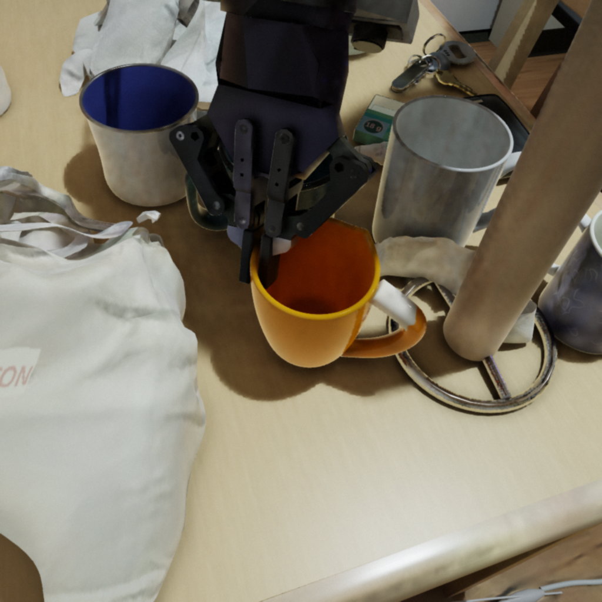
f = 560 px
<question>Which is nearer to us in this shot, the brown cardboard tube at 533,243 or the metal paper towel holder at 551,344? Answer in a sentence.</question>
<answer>The closer one is the brown cardboard tube.</answer>
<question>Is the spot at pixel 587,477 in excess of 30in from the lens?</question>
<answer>No</answer>
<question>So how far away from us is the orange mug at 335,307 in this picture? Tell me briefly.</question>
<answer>Estimated at 17.2in.</answer>
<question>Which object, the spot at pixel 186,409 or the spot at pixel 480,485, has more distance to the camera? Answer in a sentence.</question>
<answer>The spot at pixel 480,485 is deeper.</answer>
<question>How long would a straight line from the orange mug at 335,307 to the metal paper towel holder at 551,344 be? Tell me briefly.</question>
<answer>Roughly 6.8in.</answer>
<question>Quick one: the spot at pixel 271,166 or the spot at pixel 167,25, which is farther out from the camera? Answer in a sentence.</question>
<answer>The spot at pixel 167,25 is further.</answer>
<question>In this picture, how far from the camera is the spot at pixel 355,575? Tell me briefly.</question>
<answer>Estimated at 13.5in.</answer>
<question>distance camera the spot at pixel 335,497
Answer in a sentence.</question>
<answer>The spot at pixel 335,497 sits about 14.5in away.</answer>
